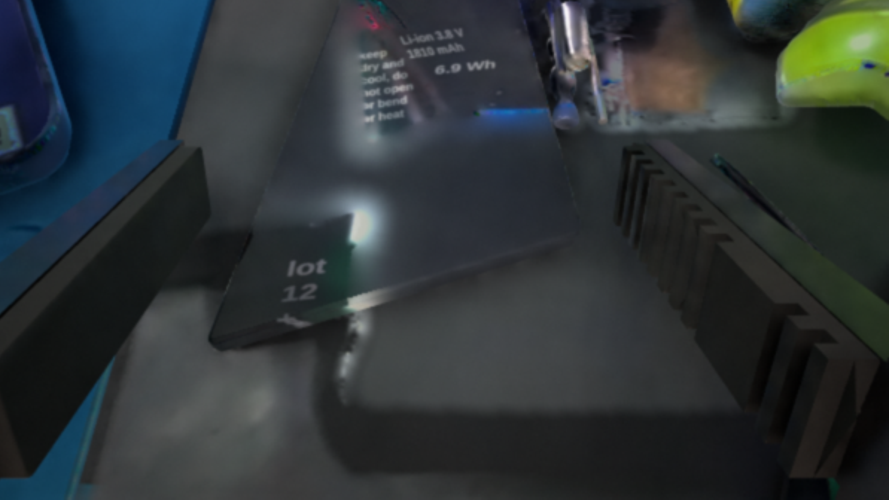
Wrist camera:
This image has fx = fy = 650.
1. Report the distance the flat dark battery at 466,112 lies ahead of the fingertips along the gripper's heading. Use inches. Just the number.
0.9
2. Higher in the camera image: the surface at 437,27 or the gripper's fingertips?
the surface at 437,27
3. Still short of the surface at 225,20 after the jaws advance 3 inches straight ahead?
no
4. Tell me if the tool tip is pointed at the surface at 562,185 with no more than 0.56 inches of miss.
no
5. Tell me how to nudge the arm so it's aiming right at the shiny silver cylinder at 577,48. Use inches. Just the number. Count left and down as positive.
[-1.1, -0.6]
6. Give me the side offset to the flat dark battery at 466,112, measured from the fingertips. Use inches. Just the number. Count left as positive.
-0.4
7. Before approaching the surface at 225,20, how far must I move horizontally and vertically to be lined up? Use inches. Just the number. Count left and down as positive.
[+1.5, -0.7]
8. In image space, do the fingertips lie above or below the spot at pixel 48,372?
above
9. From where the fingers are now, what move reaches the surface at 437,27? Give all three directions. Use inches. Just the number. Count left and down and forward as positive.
[-0.2, -0.7, +1.6]
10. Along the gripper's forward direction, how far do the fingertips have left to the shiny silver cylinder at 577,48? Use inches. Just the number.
1.0
